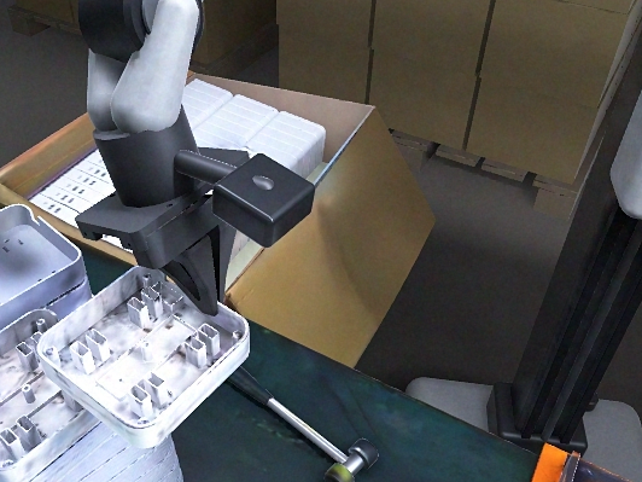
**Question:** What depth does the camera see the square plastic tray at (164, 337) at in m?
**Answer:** Depth: 0.47 m.

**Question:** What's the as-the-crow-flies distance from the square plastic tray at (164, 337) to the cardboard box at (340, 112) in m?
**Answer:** That's roughly 0.87 m.

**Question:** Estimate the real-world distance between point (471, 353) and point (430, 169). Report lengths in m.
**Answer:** I'd say 0.79 m.

